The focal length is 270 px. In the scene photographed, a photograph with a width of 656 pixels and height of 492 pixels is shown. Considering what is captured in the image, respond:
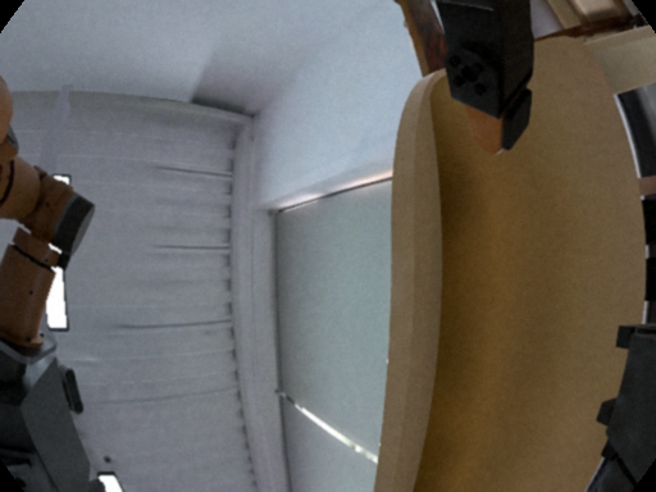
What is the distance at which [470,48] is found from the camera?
0.056 m

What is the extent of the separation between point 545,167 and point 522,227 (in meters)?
0.034

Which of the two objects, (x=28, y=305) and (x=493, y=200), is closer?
(x=493, y=200)

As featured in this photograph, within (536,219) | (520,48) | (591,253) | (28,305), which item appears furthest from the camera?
(28,305)

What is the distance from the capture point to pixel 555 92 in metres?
0.088

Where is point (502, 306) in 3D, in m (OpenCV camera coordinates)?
(0.090, 0.031, 0.117)

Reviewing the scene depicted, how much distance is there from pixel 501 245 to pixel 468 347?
0.059 m

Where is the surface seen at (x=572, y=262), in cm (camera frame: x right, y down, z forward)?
(11.3, 0.7, 8.9)

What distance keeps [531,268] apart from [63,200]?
2.125 feet

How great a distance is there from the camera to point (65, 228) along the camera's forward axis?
1.087ft

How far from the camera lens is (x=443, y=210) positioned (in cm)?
14.9

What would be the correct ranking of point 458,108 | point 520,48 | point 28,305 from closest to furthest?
1. point 520,48
2. point 458,108
3. point 28,305

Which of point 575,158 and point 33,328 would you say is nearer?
point 575,158

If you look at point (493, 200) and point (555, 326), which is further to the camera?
point (493, 200)

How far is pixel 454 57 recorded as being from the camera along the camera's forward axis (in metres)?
0.062

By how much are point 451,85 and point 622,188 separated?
0.311 feet

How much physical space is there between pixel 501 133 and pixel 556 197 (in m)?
0.050

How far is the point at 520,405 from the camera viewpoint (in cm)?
9.8

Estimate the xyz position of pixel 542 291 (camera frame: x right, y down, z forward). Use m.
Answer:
(0.104, 0.022, 0.100)

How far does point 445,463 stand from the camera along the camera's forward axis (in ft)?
0.409

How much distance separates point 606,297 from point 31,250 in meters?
0.690

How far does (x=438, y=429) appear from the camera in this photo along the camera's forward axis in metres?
0.135

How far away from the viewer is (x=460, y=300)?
0.450 feet
